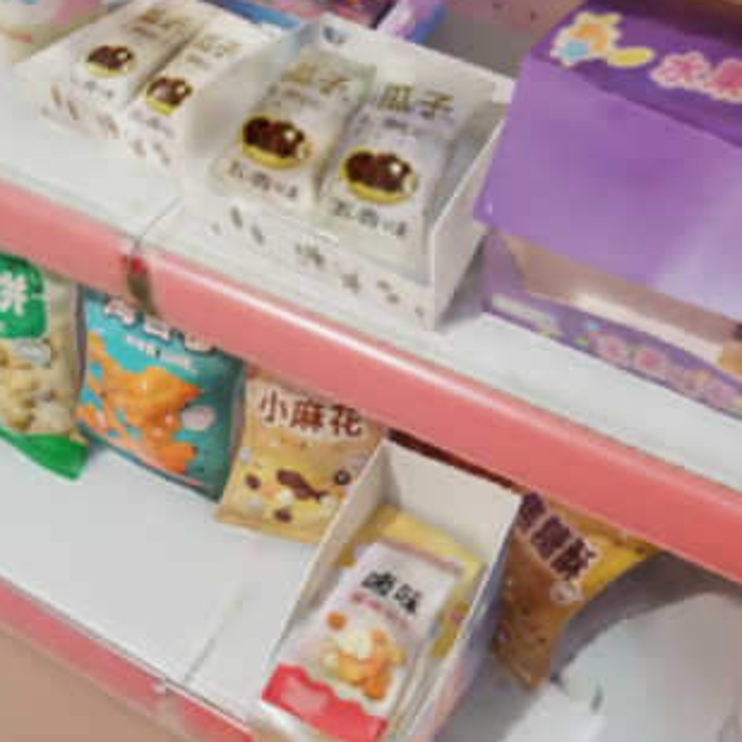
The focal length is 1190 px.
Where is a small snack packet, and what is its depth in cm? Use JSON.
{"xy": [407, 582], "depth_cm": 80.7}
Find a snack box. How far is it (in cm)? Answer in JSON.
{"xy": [409, 486], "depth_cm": 83.8}
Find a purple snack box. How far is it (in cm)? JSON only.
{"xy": [714, 150], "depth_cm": 50.3}
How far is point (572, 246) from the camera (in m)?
0.517
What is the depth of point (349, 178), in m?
0.588
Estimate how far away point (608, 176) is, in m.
0.513
